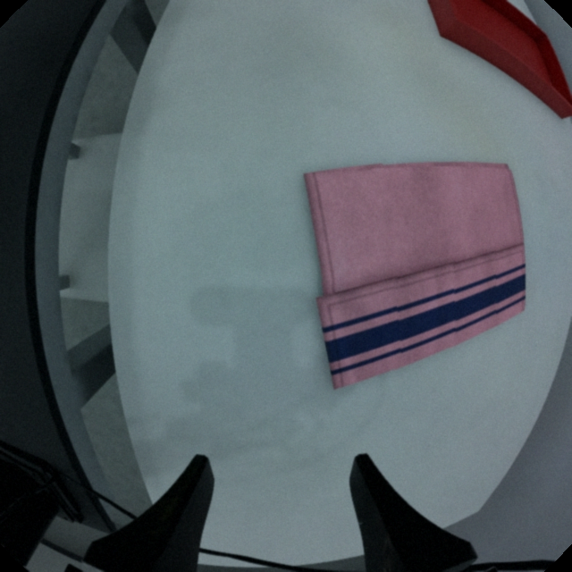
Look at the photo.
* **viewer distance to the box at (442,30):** 17.0 centimeters
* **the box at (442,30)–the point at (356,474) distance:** 42.6 centimeters
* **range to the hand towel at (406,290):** 20.1 centimeters
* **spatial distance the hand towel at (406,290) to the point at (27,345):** 28.8 centimeters
